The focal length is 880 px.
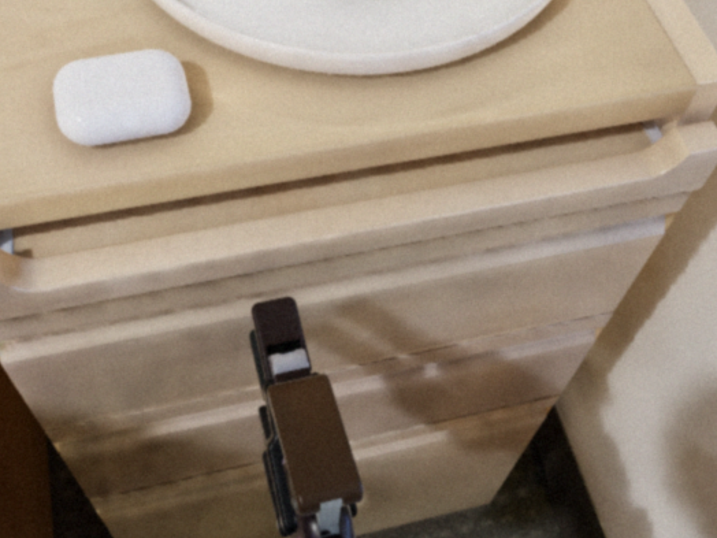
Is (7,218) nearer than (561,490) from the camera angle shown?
Yes

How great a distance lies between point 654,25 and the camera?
1.532ft

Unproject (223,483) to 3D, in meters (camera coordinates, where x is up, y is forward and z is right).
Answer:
(-0.176, 0.718, -0.111)

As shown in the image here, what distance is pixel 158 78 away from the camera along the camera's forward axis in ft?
1.296

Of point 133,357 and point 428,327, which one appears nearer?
point 133,357

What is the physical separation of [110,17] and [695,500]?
0.624 metres

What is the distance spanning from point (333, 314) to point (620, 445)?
0.500 metres

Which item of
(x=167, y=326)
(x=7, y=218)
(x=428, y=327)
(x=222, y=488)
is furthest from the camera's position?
(x=222, y=488)

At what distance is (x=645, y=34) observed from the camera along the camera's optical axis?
46.3 centimetres

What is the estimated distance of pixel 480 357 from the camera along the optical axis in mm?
633

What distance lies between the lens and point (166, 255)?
414mm

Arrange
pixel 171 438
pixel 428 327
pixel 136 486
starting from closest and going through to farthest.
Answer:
pixel 428 327 → pixel 171 438 → pixel 136 486

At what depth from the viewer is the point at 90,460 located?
1.965 feet

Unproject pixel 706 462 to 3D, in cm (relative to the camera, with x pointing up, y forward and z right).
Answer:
(-16.2, 74.0, 29.2)

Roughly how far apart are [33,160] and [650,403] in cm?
61.8

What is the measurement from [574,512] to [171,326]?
0.706 m

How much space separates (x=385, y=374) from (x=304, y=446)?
0.259 meters

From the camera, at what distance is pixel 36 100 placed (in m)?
0.413

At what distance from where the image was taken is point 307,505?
1.148 feet

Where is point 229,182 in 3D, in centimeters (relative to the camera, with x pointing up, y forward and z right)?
(4.1, 41.2, -6.1)

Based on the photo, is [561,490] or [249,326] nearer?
[249,326]

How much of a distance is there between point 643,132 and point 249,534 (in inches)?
22.13

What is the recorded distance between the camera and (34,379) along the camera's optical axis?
0.481m
